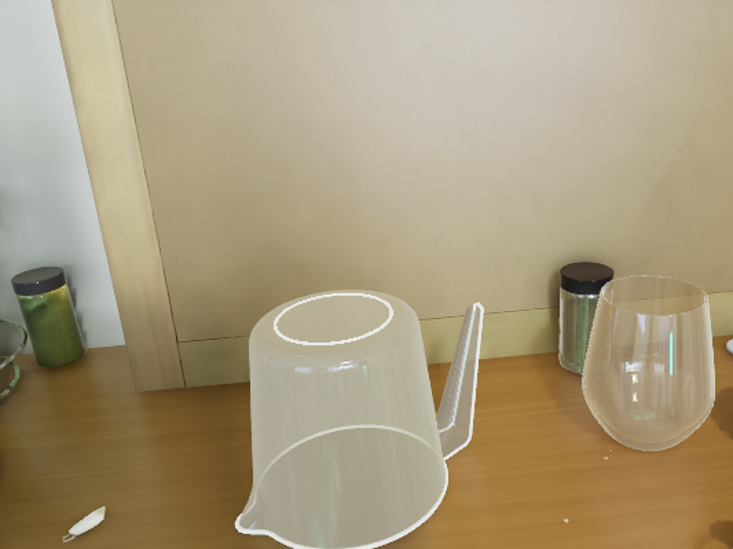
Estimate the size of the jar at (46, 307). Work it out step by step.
Actual size: about 9.5 cm
Edges: (35, 268), (63, 365)
Size in pixels = sqrt((63 - 35)^2 + (365 - 268)^2) = 101 px
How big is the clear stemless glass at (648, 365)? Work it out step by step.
Actual size: about 12.2 cm
Edges: (648, 275), (648, 450)
Size in pixels = 450 - 275 = 175 px
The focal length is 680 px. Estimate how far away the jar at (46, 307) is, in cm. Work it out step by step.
Depth = focal length * actual size / size in pixels = 680 * 9.5 / 101 = 64.0 cm
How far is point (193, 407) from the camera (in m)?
0.56
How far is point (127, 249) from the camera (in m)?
0.55
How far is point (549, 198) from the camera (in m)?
0.57
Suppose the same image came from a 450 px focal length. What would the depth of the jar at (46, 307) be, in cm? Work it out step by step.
Depth = focal length * actual size / size in pixels = 450 * 9.5 / 101 = 42.3 cm
